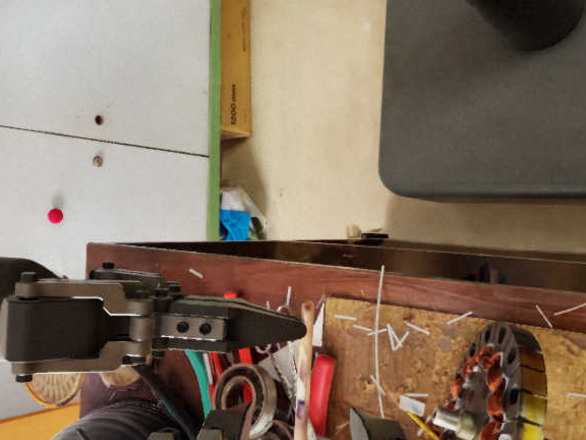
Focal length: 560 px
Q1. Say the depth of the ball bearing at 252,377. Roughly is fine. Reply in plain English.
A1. From where the picture was taken, the ball bearing at 252,377 is about 20 inches away.

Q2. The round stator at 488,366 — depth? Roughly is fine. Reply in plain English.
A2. The round stator at 488,366 lies at roughly 13 inches from the camera.

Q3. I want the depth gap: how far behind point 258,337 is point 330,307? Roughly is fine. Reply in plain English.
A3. Compared with point 258,337, point 330,307 is farther from the lens by 9 inches.

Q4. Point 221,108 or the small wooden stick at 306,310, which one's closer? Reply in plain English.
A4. Between point 221,108 and the small wooden stick at 306,310, the nearer to the camera turns out to be the small wooden stick at 306,310.

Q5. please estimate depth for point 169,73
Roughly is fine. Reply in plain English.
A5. Relative to the camera, point 169,73 sits at a depth of 52 inches.

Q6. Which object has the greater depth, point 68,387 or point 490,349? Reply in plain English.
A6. Out of point 68,387 and point 490,349, the one further from the camera is point 68,387.

